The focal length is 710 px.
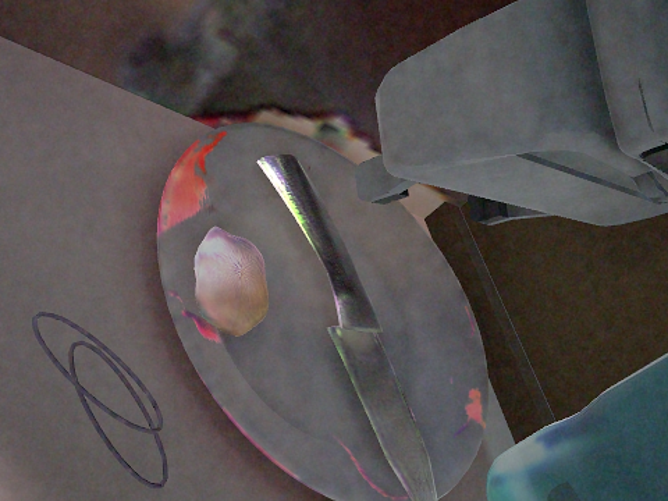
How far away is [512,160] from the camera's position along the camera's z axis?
252mm

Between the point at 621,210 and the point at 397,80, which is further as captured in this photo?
the point at 621,210

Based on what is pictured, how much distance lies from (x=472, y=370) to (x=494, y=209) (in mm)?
104

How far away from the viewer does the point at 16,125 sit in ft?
1.06

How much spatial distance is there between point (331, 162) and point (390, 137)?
0.709 feet

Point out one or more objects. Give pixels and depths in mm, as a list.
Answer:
- metal kitchen utensil (350, 304): 370 mm

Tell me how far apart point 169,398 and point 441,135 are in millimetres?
153

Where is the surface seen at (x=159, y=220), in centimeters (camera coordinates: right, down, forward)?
(-8.0, -1.4, 32.4)

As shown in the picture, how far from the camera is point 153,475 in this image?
0.26m

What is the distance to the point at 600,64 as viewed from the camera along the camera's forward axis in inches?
8.37

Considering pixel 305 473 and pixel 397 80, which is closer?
pixel 397 80

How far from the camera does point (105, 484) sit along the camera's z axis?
0.25 meters

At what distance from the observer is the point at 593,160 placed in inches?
10.73

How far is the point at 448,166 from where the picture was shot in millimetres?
240

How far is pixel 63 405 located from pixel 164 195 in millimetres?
116

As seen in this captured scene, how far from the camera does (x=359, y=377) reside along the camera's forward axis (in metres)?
0.35

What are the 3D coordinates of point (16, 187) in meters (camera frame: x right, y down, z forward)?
(-0.137, -0.027, 0.301)

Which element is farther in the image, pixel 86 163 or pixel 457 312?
pixel 457 312
